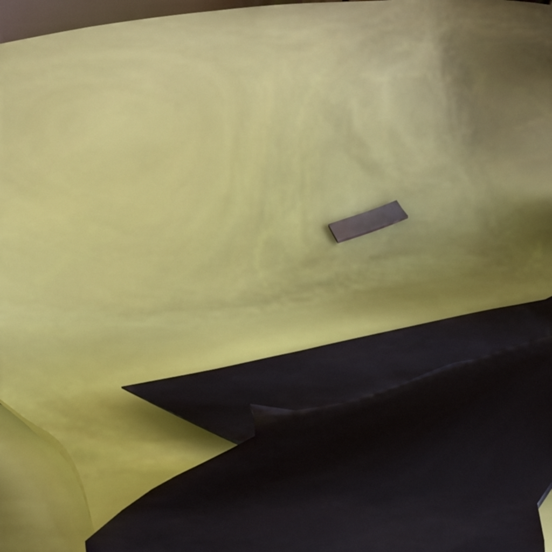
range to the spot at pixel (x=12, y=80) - 117 centimetres.
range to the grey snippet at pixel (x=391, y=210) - 114 centimetres.
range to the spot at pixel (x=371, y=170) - 116 centimetres.
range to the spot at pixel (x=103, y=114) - 115 centimetres.
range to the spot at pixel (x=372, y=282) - 108 centimetres.
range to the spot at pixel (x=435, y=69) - 123 centimetres.
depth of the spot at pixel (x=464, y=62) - 123 centimetres.
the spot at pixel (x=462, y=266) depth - 111 centimetres.
